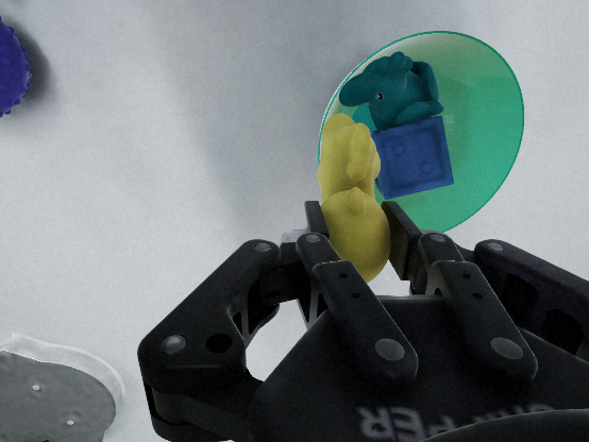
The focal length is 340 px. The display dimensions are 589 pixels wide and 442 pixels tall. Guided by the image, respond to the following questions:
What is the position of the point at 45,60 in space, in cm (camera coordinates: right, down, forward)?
(-20.0, -12.9, 26.9)

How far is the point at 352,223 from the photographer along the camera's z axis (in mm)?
146

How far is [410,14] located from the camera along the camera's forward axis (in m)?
0.283

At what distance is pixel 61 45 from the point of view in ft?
0.873

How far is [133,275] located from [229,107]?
0.206 m

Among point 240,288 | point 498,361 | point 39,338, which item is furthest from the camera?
point 39,338

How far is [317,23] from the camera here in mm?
279

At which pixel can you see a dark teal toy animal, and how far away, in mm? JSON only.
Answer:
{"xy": [394, 84], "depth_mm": 239}

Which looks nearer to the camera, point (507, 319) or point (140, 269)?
point (507, 319)

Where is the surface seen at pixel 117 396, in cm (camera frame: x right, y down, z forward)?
(-21.9, 21.7, 42.5)

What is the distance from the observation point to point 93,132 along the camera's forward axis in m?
0.297

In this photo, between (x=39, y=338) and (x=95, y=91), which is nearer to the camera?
(x=95, y=91)

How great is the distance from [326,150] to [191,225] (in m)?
0.212

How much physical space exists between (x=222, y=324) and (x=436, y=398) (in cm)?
4.9

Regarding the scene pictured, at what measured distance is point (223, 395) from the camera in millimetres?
76

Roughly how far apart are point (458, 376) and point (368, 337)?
21 millimetres

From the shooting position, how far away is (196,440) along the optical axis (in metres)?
0.084

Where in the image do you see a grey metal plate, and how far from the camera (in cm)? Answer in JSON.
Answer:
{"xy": [1, 391], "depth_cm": 39.2}

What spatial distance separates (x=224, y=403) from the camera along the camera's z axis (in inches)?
2.94
